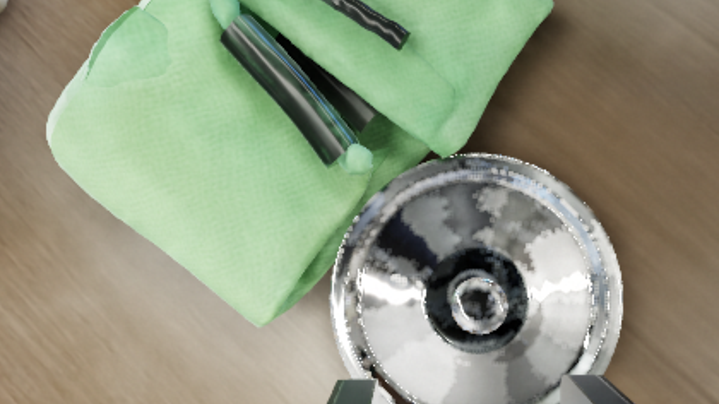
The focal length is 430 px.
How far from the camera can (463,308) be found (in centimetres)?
13.1

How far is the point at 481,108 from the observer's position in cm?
13.1

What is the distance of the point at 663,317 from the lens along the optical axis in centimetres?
13.4

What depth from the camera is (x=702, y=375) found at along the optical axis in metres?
0.131

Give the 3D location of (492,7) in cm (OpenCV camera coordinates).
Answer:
(4.2, -6.1, 12.7)

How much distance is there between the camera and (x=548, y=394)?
0.456ft

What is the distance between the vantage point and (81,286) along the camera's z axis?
0.176m

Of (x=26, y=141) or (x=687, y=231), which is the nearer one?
(x=687, y=231)

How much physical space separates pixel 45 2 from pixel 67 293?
0.114 meters

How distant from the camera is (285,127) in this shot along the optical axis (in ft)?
0.466

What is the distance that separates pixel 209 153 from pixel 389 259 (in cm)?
6.6

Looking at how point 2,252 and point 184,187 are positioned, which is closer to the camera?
point 184,187

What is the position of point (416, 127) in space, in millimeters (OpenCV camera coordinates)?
(19, -24, 133)

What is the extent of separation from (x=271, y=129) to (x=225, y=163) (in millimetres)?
18

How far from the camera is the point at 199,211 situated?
0.440 feet

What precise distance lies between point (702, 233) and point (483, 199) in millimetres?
77
